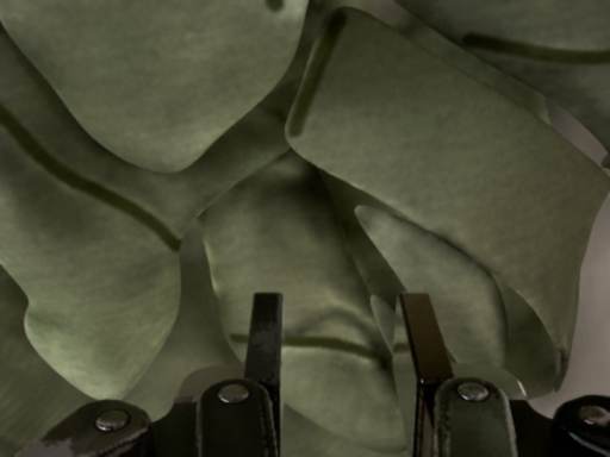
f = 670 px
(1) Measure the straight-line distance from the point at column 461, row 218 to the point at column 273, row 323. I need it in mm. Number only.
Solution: 56
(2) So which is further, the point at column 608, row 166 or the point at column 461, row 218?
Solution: point at column 608, row 166
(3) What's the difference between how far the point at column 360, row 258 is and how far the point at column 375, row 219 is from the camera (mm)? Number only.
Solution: 53
